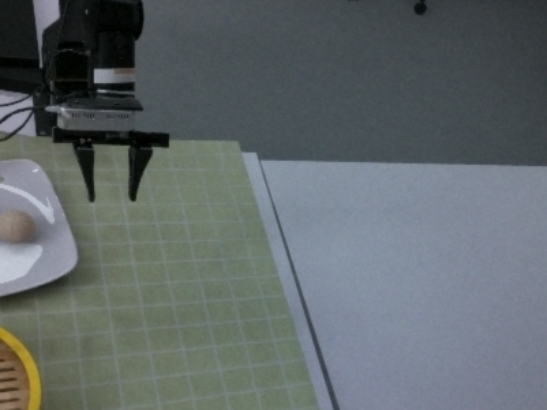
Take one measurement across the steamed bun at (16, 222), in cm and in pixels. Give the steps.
Real span: about 4.8 cm
Endpoints: (16, 210), (16, 243)
Span in pixels = 243 - 210 = 33 px
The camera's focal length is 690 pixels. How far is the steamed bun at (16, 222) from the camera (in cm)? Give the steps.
Depth = focal length * real span / span in pixels = 690 * 4.8 / 33 = 100.4 cm
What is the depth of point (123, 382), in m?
0.940
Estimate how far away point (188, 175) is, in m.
1.201
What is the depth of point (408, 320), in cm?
116.6
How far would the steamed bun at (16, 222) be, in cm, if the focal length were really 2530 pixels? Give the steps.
Depth = focal length * real span / span in pixels = 2530 * 4.8 / 33 = 368.0 cm
